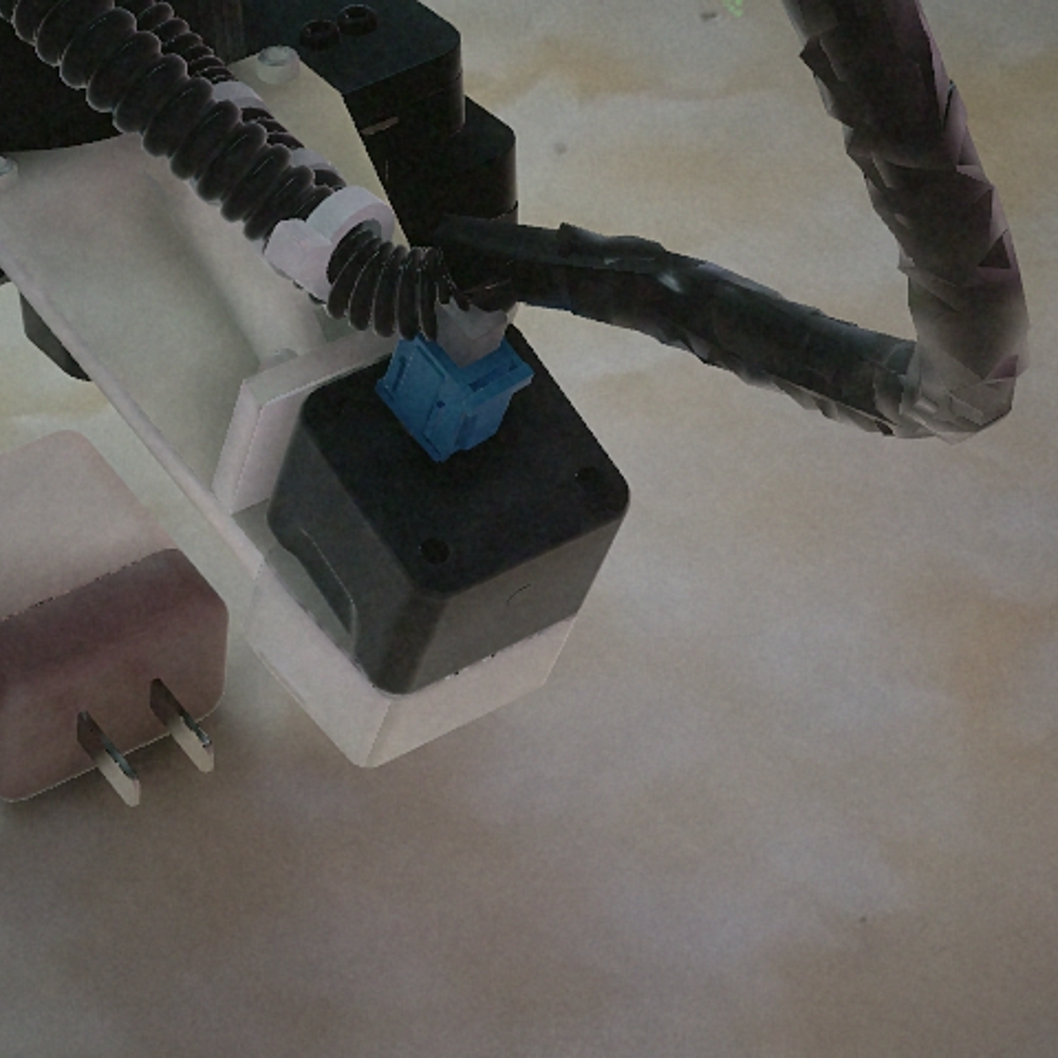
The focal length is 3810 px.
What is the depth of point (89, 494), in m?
0.58
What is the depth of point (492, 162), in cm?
51.9
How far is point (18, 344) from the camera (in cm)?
64.1
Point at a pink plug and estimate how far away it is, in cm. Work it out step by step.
Position in the image: (117, 631)
Edge pixels: (78, 775), (85, 436)
Apparent span = sqrt((85 - 78)^2 + (775 - 436)^2) = 339 px
Real span ≈ 5.4 cm
Depth = focal length * real span / apparent span = 3810 * 5.4 / 339 = 60.7 cm
